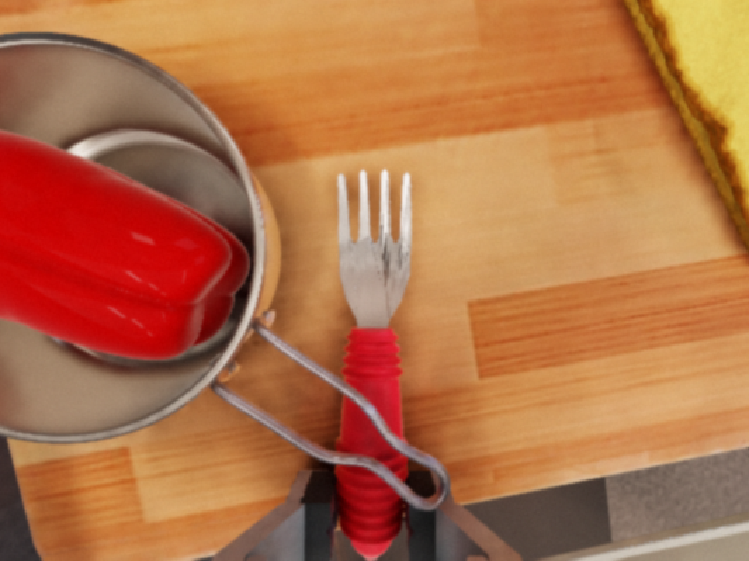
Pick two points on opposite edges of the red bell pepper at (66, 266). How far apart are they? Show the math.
Real size ~ 4.2 cm
Opposite edges: (44, 333), (102, 164)
Apparent size = sqrt((102 - 44)**2 + (333 - 164)**2) = 179 px
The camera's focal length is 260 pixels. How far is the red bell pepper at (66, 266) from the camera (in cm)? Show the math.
Depth = focal length * real size / apparent size = 260 * 4.2 / 179 = 6.1 cm
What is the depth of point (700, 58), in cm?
9.4
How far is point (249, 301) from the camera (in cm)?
6.8
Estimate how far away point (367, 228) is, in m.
0.098
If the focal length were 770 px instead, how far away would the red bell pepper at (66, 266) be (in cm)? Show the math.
Depth = focal length * real size / apparent size = 770 * 4.2 / 179 = 18.1 cm
